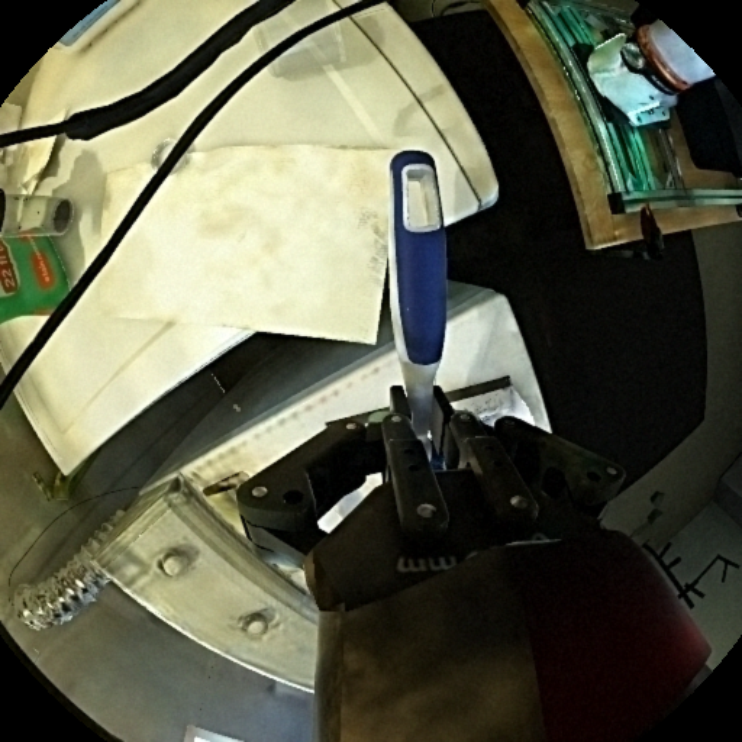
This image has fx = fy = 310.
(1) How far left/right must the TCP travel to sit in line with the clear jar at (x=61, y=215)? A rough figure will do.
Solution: 33 centimetres left
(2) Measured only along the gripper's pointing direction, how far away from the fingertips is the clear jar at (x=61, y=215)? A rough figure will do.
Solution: 7 centimetres
